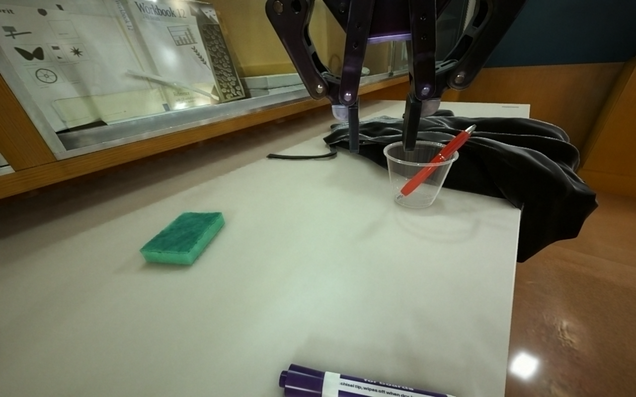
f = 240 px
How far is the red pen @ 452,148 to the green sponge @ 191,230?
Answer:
Roughly 14.0 inches
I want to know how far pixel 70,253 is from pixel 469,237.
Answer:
Roughly 19.7 inches
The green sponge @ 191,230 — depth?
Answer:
Roughly 11.7 inches
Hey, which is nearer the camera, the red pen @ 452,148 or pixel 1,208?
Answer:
The red pen @ 452,148
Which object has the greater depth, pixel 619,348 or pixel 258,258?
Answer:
Pixel 619,348
